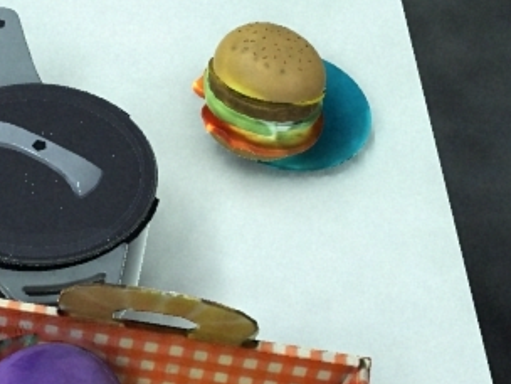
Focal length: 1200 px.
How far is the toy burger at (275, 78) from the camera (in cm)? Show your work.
Physical size ≈ 7.8 cm
Edge pixels: (229, 151), (303, 37)
Size in pixels = √((303 - 229)² + (151 - 37)²) = 136 px
Depth = focal length · physical size / size in pixels = 1200 · 7.8 / 136 = 68.8 cm
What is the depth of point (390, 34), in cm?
80.3
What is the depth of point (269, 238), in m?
0.670
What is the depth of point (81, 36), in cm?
74.9
